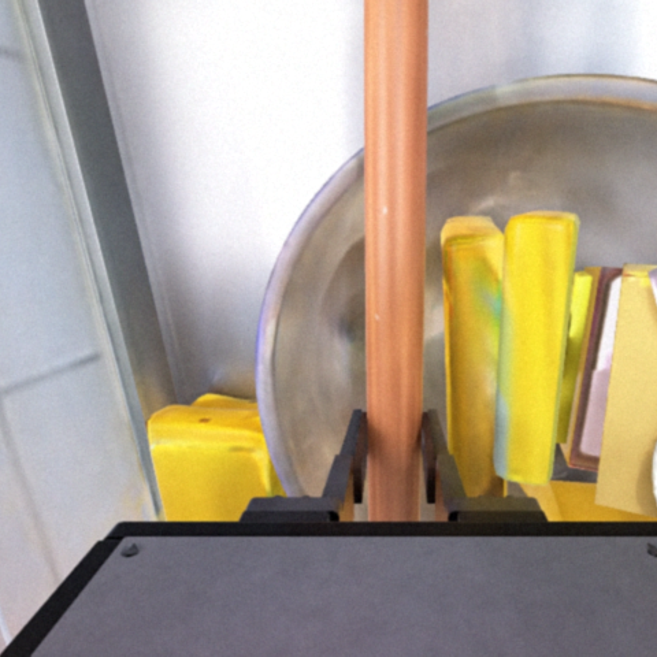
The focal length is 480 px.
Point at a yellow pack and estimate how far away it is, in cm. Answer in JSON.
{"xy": [468, 236], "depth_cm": 21.7}
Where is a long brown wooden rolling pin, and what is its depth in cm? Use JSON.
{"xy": [394, 383], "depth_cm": 19.4}
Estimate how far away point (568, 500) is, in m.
0.296
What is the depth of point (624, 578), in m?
0.103
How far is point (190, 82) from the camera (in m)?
0.329
